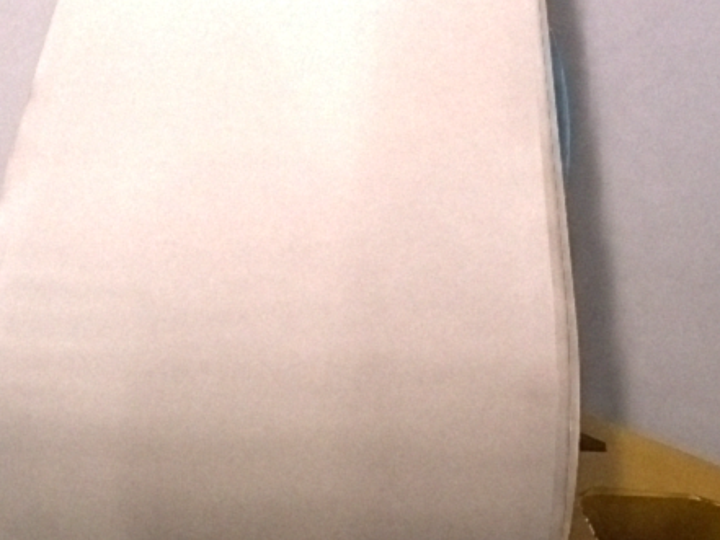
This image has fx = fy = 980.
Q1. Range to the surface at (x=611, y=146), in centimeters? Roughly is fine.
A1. 14

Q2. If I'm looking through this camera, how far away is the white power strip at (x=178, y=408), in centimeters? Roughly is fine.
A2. 4

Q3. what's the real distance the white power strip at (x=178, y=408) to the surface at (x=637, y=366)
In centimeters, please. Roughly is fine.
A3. 9

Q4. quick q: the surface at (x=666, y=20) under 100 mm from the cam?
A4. no

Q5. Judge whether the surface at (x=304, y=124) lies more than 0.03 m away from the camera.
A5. yes

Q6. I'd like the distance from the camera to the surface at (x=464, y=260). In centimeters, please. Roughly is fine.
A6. 4

